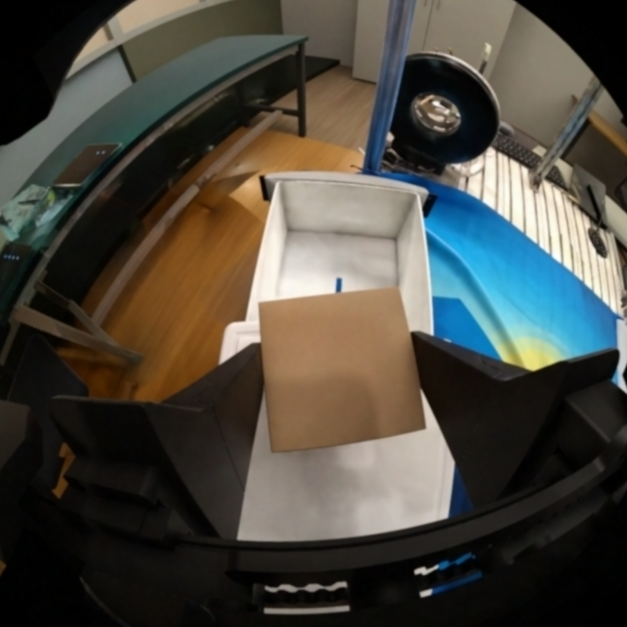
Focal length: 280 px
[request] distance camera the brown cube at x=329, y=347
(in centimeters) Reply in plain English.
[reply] The z-distance from the camera to the brown cube at x=329, y=347 is 10.5 cm.
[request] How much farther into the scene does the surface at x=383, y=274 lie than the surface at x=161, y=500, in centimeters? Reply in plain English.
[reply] Seen from the camera, the surface at x=383, y=274 lies further off than the surface at x=161, y=500 by about 27.7 cm.
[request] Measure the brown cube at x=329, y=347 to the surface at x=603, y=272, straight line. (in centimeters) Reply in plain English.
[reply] From the brown cube at x=329, y=347 to the surface at x=603, y=272 it is 85.3 cm.
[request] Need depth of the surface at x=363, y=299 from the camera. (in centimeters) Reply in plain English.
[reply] Along the camera's viewing axis, the surface at x=363, y=299 is 11.1 cm out.
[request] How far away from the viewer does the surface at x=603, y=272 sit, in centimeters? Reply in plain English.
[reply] From the viewpoint of this photo, the surface at x=603, y=272 is 45.6 cm away.
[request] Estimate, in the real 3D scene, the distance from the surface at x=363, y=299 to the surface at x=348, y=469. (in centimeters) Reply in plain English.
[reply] Going straight from the surface at x=363, y=299 to the surface at x=348, y=469 covers 11.3 cm.
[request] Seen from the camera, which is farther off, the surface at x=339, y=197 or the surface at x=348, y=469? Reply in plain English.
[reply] Out of the surface at x=339, y=197 and the surface at x=348, y=469, the one further from the camera is the surface at x=339, y=197.
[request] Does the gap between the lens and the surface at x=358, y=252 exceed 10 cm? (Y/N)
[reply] Y
